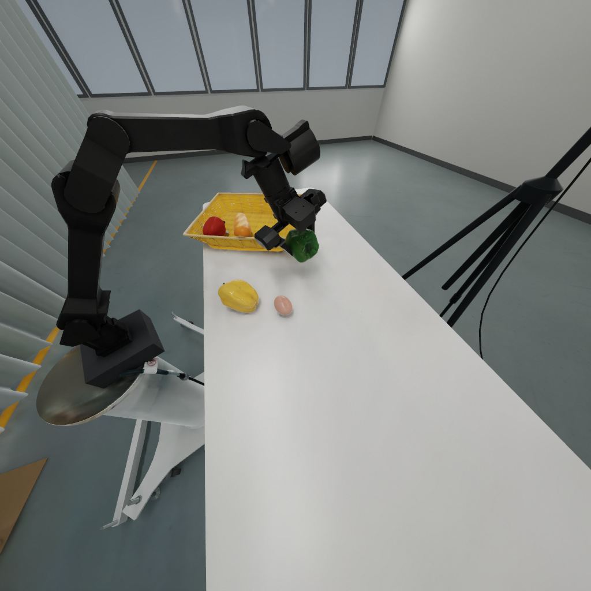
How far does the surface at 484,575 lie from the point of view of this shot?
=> 9 inches.
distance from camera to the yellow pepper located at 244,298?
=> 18 inches.
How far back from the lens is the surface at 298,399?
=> 14 inches.
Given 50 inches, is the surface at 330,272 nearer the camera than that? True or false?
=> True.
